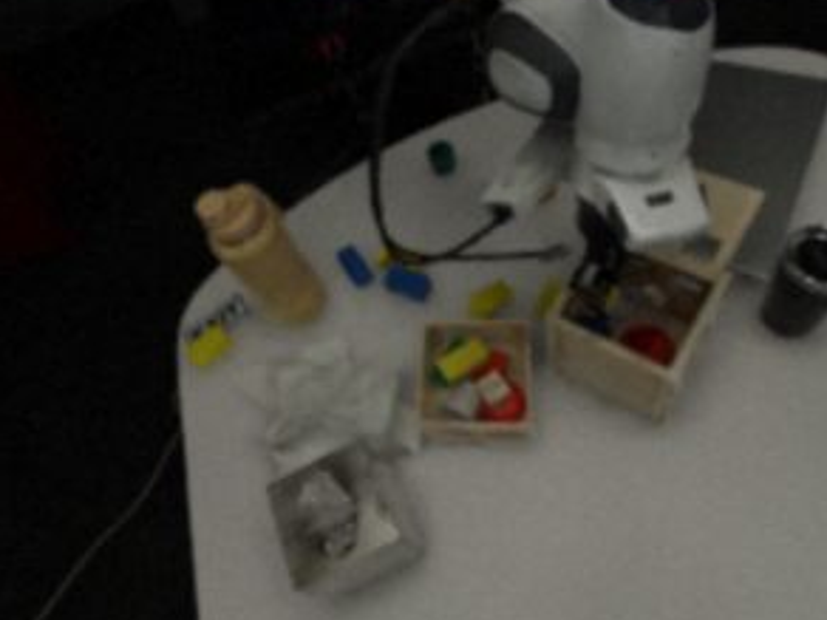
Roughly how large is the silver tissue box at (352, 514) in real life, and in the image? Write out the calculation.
Real size: about 14.2 cm
Edge pixels: (283, 549), (398, 492)
Size in pixels = sqrt((398 - 283)^2 + (549 - 492)^2) = 128 px
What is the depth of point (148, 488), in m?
1.591
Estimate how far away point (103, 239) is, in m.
2.101
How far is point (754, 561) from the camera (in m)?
0.640
